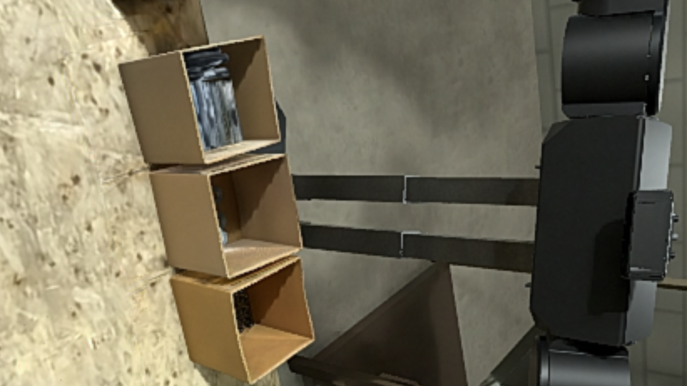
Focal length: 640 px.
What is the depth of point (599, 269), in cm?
74.0
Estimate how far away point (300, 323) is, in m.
0.765
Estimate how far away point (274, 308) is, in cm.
78.8
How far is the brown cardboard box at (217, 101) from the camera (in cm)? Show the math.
Actual span ≈ 15.1 cm
Endpoints: (132, 119), (273, 91)
Apparent span = √((273 − 132)² + (119 − 91)²) = 144 px
Depth = focal length × actual span ÷ apparent span = 640 × 15.1 ÷ 144 = 67.1 cm
